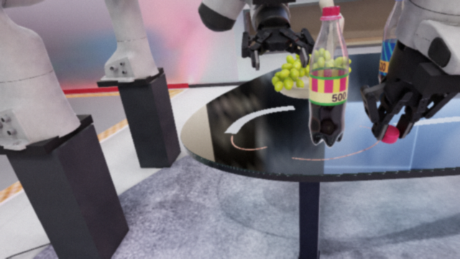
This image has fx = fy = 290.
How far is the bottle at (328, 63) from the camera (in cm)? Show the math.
True span ≈ 23.2 cm
Opposite edges: (328, 147), (329, 6)
Span in pixels = √((329 - 328)² + (147 - 6)²) = 141 px
Depth = focal length × true span / span in pixels = 290 × 23.2 / 141 = 47.7 cm
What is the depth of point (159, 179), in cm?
116.5
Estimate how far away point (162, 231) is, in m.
0.90
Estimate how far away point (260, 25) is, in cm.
62.3
